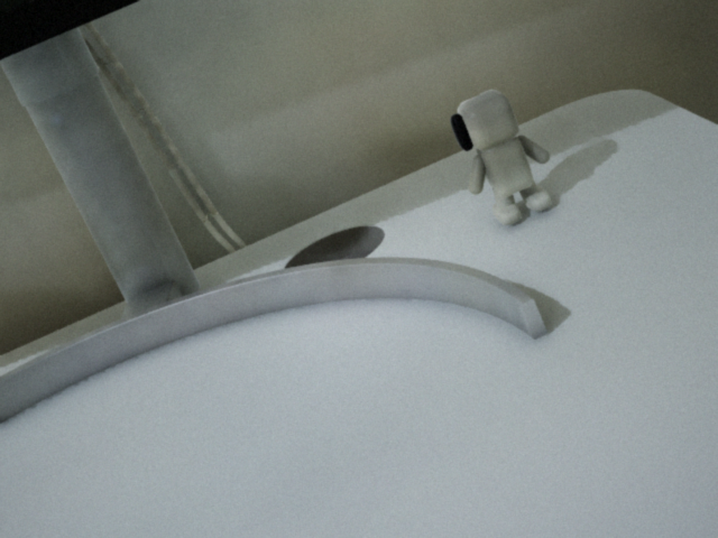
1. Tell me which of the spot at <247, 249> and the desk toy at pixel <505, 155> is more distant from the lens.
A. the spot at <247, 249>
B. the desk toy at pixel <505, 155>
A
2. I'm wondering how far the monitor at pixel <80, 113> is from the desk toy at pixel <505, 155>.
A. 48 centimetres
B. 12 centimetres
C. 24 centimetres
C
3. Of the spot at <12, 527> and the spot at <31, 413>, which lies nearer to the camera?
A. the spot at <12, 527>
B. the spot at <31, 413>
A
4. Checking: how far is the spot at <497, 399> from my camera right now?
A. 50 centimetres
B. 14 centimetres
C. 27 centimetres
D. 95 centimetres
A
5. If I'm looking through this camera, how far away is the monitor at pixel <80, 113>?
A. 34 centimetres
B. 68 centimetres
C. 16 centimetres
B
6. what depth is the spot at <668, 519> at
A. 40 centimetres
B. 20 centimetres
A
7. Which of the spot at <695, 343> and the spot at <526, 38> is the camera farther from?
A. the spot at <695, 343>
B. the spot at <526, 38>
B
